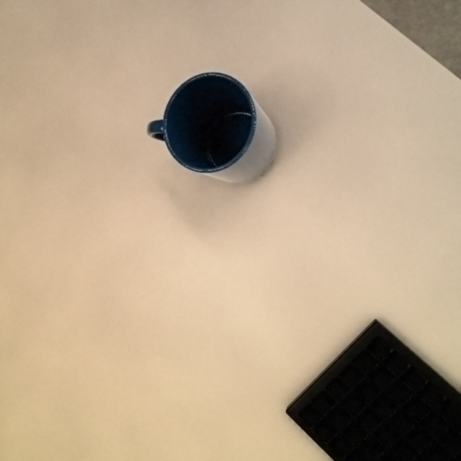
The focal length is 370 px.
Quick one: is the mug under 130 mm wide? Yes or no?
yes
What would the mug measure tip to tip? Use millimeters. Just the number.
111
